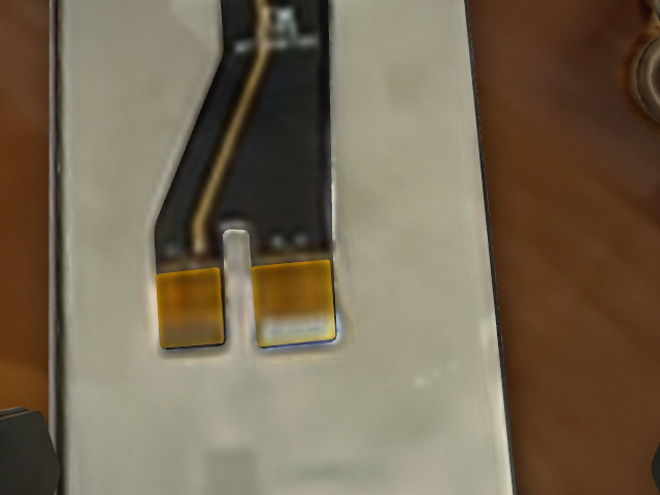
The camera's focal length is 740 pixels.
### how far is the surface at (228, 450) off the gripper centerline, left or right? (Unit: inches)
left 0.7

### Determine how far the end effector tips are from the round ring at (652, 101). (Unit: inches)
3.0

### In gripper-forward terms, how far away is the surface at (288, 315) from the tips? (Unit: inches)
1.1

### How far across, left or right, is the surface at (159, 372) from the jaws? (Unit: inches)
left 1.2

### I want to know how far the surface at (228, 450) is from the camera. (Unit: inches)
4.6

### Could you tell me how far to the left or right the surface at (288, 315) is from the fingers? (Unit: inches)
left 0.4

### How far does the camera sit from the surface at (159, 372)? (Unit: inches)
4.7

